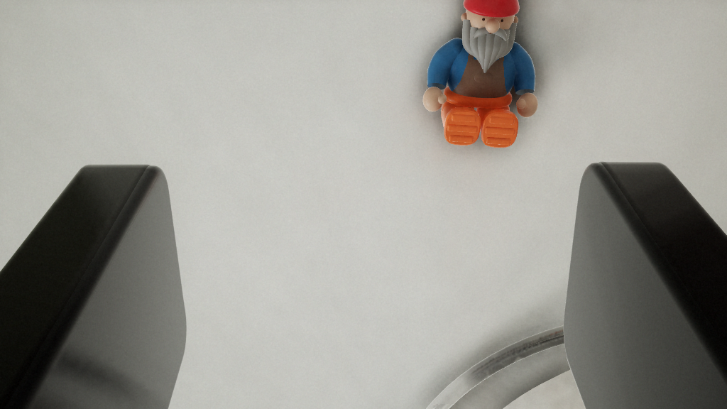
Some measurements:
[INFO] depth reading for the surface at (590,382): 0.067 m
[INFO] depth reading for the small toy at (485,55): 0.156 m
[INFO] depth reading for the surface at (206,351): 0.209 m
